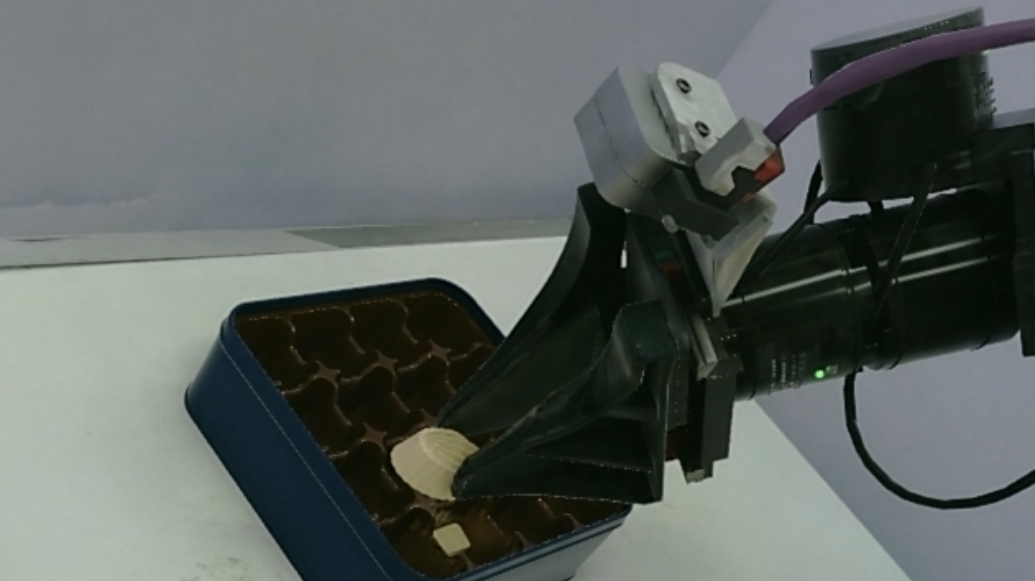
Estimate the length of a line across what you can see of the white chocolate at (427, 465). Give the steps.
Physical size ≈ 2.6 cm
Endpoints: (416, 489), (445, 430)
Apparent size = sqrt((445 - 416)^2 + (489 - 430)^2) = 66 px
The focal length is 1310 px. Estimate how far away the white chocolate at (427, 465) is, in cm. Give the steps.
Depth = focal length * physical size / apparent size = 1310 * 2.6 / 66 = 51.6 cm
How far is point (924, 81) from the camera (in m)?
0.424
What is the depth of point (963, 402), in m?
0.927
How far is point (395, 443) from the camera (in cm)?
67.9
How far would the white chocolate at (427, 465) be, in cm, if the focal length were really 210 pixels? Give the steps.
Depth = focal length * physical size / apparent size = 210 * 2.6 / 66 = 8.3 cm
